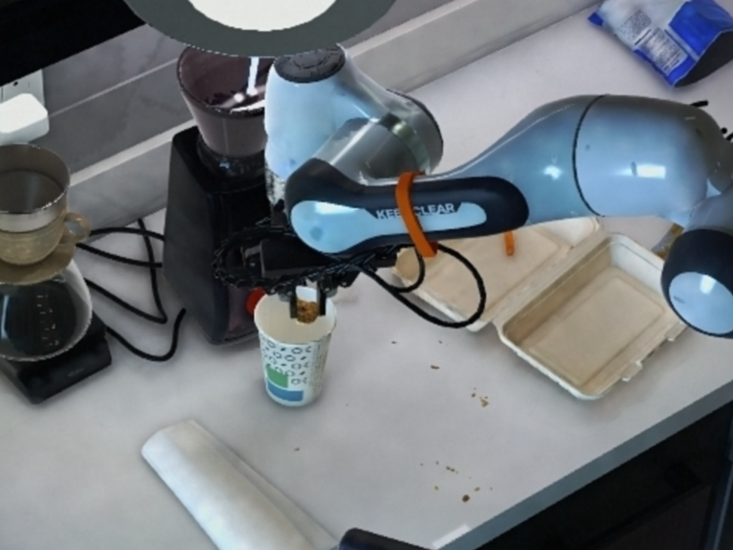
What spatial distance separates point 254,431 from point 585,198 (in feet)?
2.086

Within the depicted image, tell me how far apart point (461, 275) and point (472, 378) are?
0.507 feet

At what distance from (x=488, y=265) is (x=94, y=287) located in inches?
17.98

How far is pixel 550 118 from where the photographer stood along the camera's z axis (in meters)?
2.236

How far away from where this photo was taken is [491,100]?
3114mm

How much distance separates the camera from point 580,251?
112.90 inches

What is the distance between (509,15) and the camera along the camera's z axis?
315.1 cm

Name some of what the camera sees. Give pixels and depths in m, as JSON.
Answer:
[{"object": "glass coffee carafe", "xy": [49, 314], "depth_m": 2.699}, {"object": "metal filter", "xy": [18, 188], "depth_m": 2.681}, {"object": "coffee dripper", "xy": [51, 257], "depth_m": 2.685}, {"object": "blue snack bag", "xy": [650, 9], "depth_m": 3.184}, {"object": "folded white paper", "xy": [189, 464], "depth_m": 2.651}]

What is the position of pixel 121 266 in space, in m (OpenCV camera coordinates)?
(-0.284, -0.009, 2.884)

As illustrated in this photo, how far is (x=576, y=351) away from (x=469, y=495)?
24.1 cm

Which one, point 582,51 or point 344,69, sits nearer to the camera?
point 344,69

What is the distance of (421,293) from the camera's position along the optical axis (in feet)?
9.334

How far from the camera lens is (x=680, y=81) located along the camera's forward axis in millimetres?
3147

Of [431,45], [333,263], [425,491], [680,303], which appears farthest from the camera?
[431,45]

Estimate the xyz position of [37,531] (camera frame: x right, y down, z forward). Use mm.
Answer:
(-344, 269, 2607)

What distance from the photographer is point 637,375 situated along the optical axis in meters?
2.797

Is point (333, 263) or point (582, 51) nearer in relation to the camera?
point (333, 263)

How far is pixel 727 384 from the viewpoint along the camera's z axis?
110.13 inches
